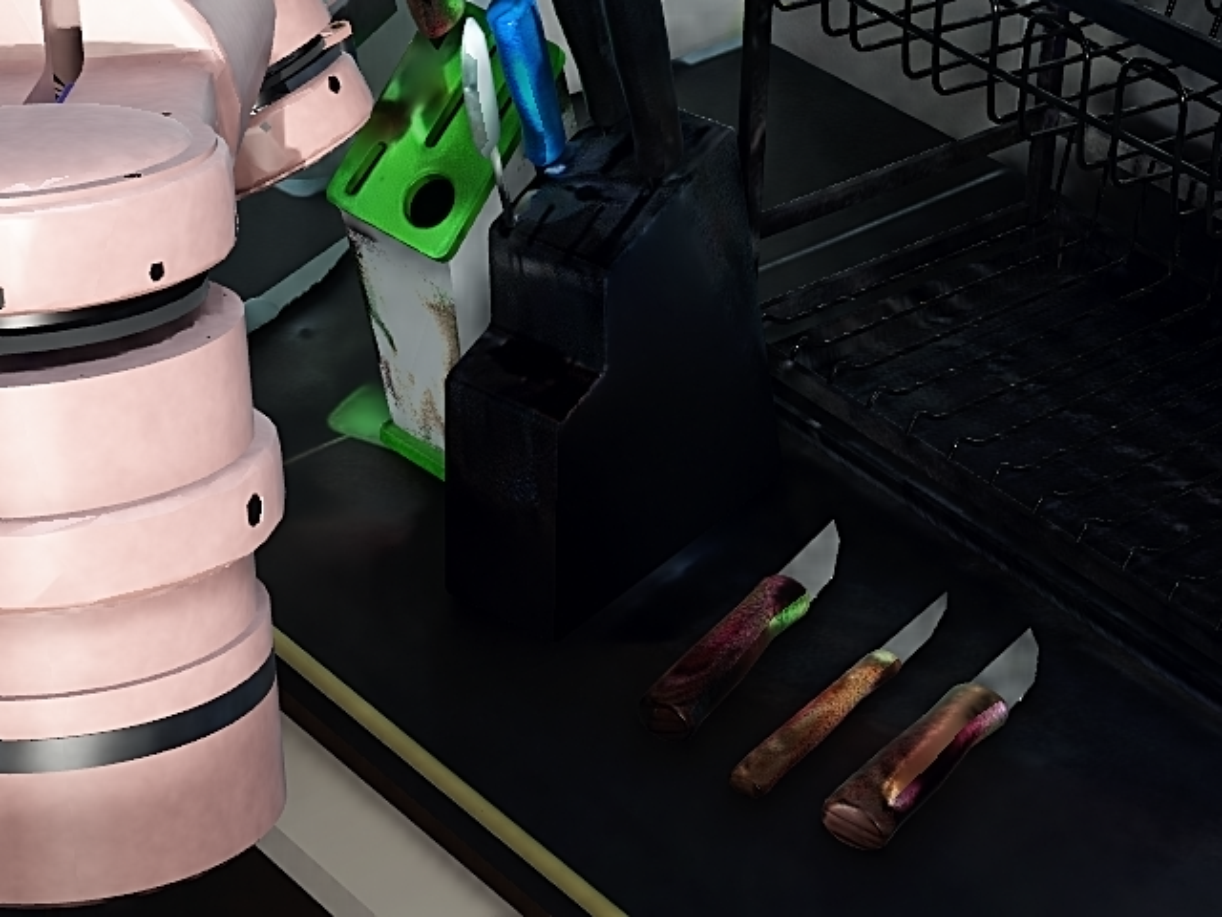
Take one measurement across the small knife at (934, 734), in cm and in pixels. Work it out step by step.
Physical span ~ 2.4 cm
Endpoints: (918, 718), (960, 760)
Apparent span = sqrt((960 - 918)**2 + (760 - 718)**2) = 59 px
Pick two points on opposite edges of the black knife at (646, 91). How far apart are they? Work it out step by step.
Physical span ~ 2.1 cm
Endpoints: (624, 96), (675, 86)
Apparent span = sqrt((675 - 624)**2 + (96 - 86)**2) = 52 px
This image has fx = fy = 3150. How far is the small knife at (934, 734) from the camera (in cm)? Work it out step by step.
Distance from the camera = focal length * physical span / apparent span = 3150 * 2.4 / 59 = 128.1 cm
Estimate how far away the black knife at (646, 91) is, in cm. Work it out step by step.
Distance from the camera = focal length * physical span / apparent span = 3150 * 2.1 / 52 = 127.2 cm
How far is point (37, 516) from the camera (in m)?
0.59
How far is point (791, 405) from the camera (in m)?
1.48
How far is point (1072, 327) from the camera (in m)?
1.58
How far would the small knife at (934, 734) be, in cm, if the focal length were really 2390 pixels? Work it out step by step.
Distance from the camera = focal length * physical span / apparent span = 2390 * 2.4 / 59 = 97.2 cm
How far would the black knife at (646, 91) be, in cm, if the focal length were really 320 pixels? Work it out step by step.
Distance from the camera = focal length * physical span / apparent span = 320 * 2.1 / 52 = 12.9 cm
